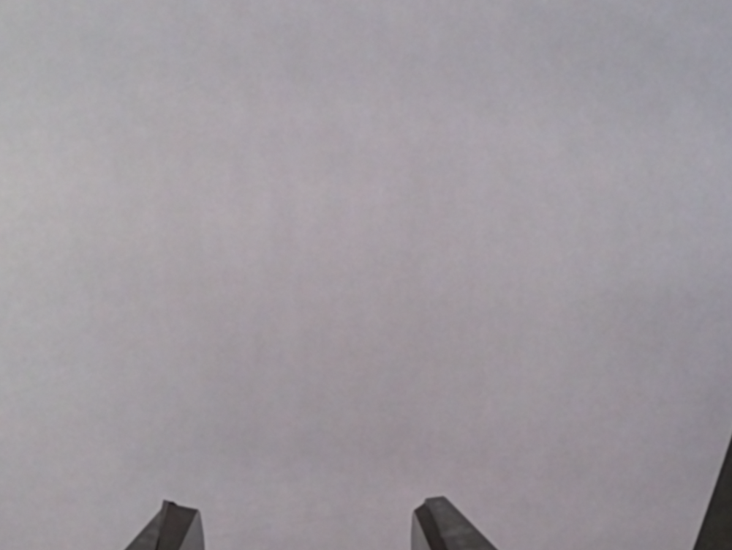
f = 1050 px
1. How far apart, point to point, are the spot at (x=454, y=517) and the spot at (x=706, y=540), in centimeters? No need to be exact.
110 centimeters
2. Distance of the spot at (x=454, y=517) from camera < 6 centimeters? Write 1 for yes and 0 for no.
0
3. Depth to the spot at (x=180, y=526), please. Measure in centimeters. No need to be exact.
13 centimeters
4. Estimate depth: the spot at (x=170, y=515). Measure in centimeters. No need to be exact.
13 centimeters
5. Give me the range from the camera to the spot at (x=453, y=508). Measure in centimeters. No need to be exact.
14 centimeters
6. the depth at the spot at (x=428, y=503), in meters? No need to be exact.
0.14 meters
